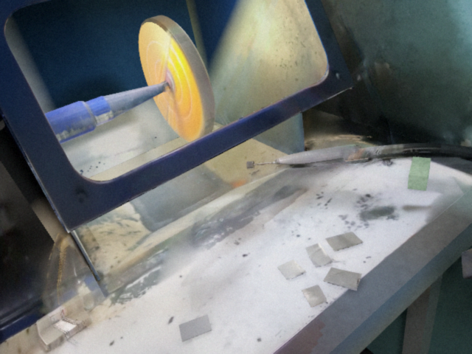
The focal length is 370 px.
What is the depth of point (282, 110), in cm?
42.6
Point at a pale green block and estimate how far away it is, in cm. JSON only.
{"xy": [420, 175], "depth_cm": 50.6}
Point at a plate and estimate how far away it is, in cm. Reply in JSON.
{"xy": [290, 271], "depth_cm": 43.4}
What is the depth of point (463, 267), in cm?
29.9
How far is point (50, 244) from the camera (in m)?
0.438
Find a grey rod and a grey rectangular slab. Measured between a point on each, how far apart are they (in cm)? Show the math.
Grey rod: pixel (349, 155), depth ≈ 59.6 cm
Grey rectangular slab: pixel (198, 327), depth ≈ 39.3 cm
Gap across the image ≈ 29.9 cm
Depth gap = 59.6 - 39.3 = 20.3 cm
Straight-line distance = √(gap across the image² + depth gap²) = √(29.9² + 20.3²) = 36.1 cm
